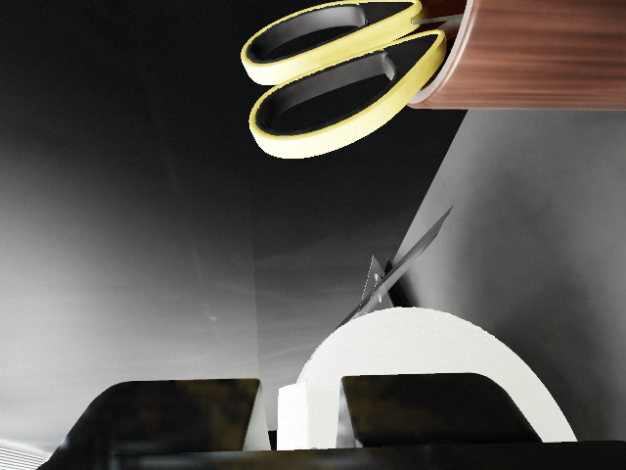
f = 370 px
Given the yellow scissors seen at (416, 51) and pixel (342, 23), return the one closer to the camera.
That would be the yellow scissors seen at (416, 51).
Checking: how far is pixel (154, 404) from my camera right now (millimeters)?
About 41mm from the camera.
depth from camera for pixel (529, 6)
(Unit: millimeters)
Pixel (529, 6) sits about 111mm away.
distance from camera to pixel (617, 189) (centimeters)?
The depth is 17.9cm.
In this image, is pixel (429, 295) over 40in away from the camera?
No
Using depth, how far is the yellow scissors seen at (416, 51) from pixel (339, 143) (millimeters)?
Around 47mm, point to point.
